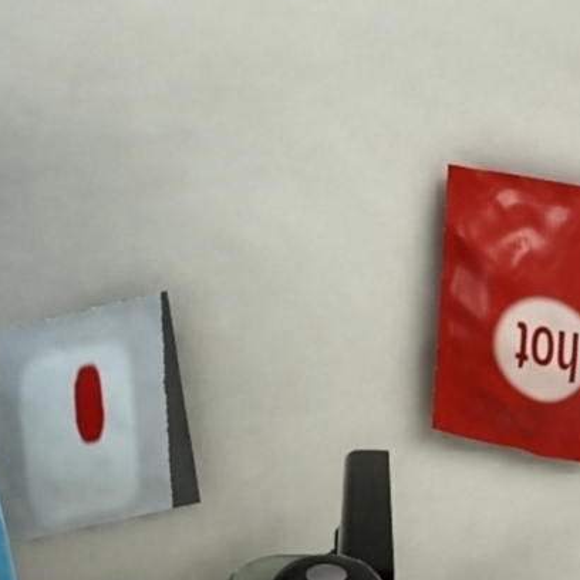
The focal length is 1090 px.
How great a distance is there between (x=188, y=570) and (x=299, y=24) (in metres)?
0.131

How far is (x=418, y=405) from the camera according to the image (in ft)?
0.795

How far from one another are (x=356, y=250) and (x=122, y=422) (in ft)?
0.209

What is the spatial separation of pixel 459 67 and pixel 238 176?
5.1cm

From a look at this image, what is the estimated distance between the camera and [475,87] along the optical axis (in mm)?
215

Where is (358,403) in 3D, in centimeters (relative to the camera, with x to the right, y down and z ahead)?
(1.5, 2.5, 24.3)

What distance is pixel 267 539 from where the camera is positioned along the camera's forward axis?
25.8 cm

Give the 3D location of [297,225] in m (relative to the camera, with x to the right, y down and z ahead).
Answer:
(0.002, -0.014, 0.229)

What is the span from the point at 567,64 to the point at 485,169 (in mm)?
27

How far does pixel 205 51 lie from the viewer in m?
0.217

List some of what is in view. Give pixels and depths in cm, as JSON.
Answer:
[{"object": "small red packet", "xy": [570, 240], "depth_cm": 21.7}, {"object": "grey packet", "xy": [63, 441], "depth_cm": 24.6}]

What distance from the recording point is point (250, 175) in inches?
8.89

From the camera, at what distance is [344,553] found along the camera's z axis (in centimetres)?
12.8

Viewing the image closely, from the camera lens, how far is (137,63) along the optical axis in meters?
0.219

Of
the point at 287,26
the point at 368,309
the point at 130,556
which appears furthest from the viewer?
the point at 130,556

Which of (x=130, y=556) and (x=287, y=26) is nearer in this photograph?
(x=287, y=26)

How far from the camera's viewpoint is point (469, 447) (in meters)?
0.245

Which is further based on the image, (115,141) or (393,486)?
(393,486)
